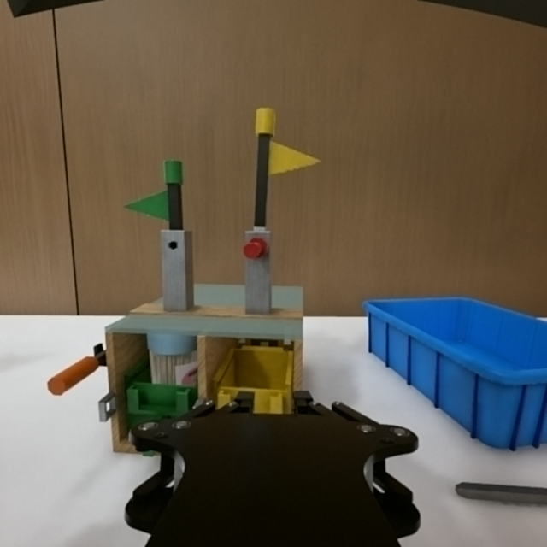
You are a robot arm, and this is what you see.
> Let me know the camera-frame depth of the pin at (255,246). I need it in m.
About 0.228 m
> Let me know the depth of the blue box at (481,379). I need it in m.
About 0.264 m
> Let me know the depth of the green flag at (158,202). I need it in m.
About 0.271 m
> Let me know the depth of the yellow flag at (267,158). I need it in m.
About 0.256 m
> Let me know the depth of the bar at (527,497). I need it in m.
About 0.210 m
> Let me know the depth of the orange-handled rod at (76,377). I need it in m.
About 0.213 m
